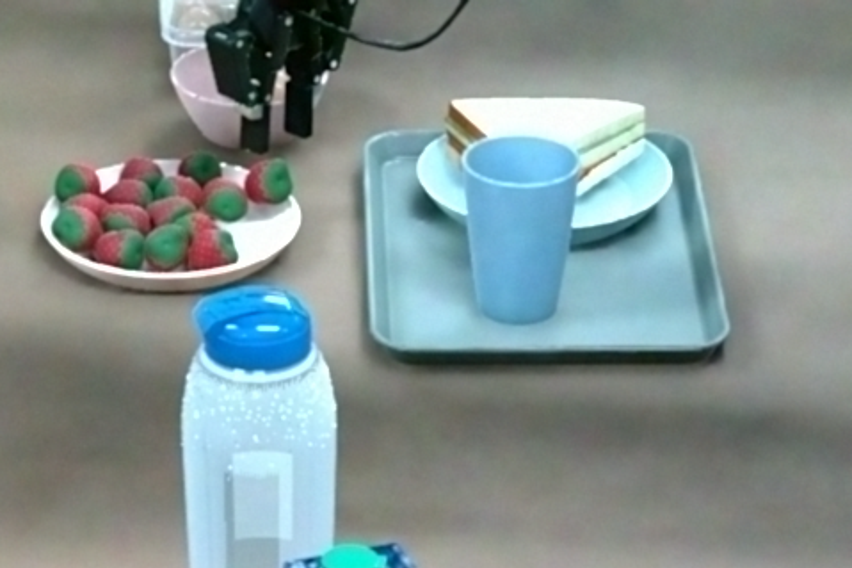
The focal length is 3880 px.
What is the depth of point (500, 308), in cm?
268.8
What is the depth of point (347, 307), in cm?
272.0
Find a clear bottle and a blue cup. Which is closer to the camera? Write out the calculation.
Clear bottle: pixel (233, 515), depth ~ 220.6 cm
Blue cup: pixel (543, 177), depth ~ 269.7 cm
Comparison: 220.6 < 269.7
Closer: clear bottle
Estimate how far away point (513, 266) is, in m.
2.662
